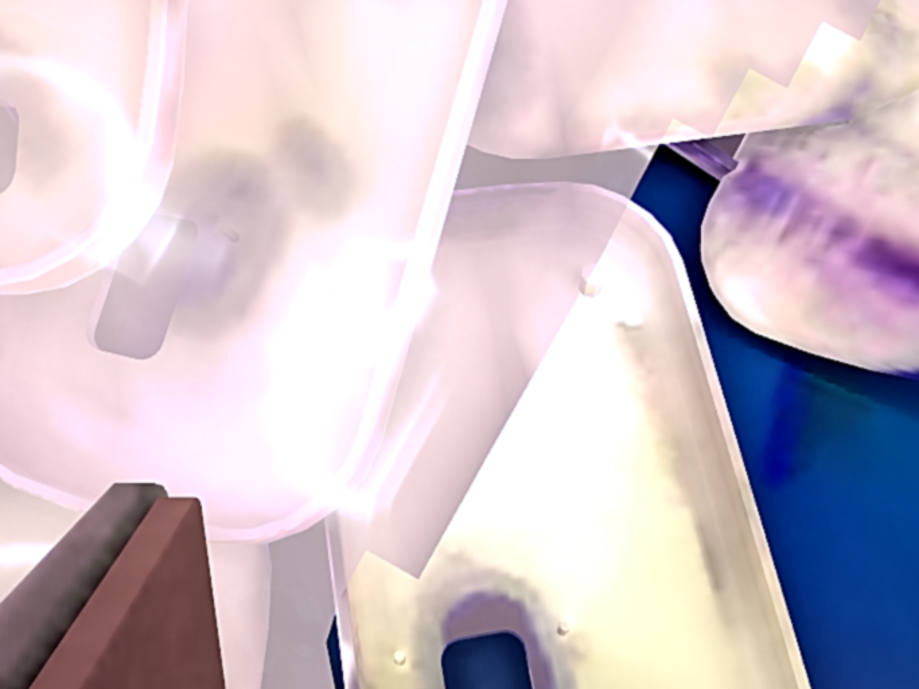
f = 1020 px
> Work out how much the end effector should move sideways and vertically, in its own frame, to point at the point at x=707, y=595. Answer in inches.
It's 0.6 inches right and 0.8 inches down.
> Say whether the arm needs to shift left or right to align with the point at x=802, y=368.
Right, I think.
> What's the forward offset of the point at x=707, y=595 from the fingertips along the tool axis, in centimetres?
Approx. 2.4 centimetres.
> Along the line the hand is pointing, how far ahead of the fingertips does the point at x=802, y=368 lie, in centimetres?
5.1 centimetres from the fingertips.
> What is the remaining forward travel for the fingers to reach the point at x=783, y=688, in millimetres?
Roughly 15 millimetres.
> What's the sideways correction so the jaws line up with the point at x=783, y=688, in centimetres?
Maybe 2.3 centimetres right.
